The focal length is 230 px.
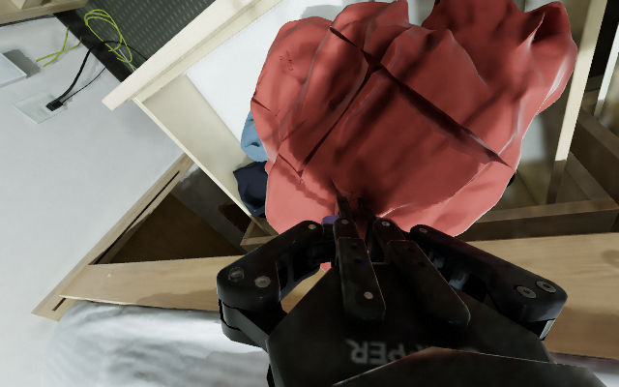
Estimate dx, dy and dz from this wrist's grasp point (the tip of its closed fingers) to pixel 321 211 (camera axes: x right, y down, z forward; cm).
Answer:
(-1.9, 0.5, 4.2)

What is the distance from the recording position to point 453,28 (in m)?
0.169

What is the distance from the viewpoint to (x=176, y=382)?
0.344 meters

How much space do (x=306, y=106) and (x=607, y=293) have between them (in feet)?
0.997

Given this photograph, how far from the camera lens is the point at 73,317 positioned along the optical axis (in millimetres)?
613

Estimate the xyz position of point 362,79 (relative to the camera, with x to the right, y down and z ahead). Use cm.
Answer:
(3.8, -8.3, 16.6)

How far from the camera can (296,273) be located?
118 mm

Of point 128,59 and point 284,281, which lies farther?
point 128,59

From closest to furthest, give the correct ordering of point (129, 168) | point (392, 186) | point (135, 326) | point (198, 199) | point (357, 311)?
point (357, 311) < point (392, 186) < point (135, 326) < point (129, 168) < point (198, 199)

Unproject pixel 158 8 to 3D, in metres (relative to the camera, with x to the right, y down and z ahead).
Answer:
(-0.614, -0.751, 0.922)

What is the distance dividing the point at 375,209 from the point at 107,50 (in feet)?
5.039

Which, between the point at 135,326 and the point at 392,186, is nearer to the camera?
the point at 392,186

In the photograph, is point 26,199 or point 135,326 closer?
point 135,326

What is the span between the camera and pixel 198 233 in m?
1.283

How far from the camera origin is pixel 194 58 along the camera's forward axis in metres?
0.322

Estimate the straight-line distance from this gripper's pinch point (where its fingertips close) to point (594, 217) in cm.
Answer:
36.3

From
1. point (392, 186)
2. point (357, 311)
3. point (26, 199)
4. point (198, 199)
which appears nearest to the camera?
point (357, 311)

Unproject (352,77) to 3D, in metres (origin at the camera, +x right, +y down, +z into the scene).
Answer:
(0.035, -0.093, 0.183)

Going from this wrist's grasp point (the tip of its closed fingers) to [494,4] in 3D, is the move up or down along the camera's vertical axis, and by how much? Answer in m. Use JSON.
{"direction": "up", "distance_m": 0.142}

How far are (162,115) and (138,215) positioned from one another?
78.9 cm

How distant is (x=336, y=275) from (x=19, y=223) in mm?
1212

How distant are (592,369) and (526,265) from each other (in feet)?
0.285

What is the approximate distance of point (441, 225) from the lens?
6.87 inches

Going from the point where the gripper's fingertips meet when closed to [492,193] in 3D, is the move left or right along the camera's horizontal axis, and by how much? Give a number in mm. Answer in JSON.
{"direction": "right", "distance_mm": 105}

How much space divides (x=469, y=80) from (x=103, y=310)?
0.850 metres

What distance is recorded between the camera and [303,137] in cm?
19.5

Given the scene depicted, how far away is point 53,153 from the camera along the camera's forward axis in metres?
0.874
